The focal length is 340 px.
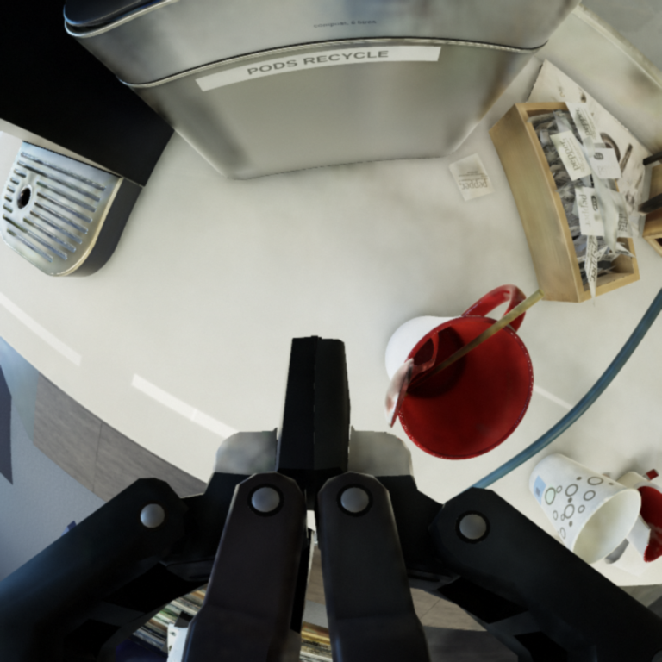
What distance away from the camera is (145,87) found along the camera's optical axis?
0.392ft

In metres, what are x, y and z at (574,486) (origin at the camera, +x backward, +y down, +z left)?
(-0.233, 0.144, -0.226)

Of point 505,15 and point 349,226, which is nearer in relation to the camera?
point 505,15

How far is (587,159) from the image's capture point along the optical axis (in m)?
0.197

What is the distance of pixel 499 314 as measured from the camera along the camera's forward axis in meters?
0.290

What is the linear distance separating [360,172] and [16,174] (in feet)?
1.309

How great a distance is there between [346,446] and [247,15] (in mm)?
152

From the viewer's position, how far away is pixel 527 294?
28.7cm

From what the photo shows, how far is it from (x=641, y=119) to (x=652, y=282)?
0.204 metres

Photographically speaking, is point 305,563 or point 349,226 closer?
point 305,563

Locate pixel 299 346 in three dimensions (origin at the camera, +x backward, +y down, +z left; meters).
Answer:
(-0.080, 0.004, 0.007)

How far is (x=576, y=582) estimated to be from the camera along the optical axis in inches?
1.25

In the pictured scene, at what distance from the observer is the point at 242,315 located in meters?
0.296

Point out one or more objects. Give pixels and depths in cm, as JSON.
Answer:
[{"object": "drip tray", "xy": [76, 230], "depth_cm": 24.8}]

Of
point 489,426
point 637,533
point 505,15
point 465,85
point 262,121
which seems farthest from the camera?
point 637,533

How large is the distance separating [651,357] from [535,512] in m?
0.244

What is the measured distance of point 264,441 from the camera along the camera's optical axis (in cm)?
6.2

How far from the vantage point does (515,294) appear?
202 millimetres
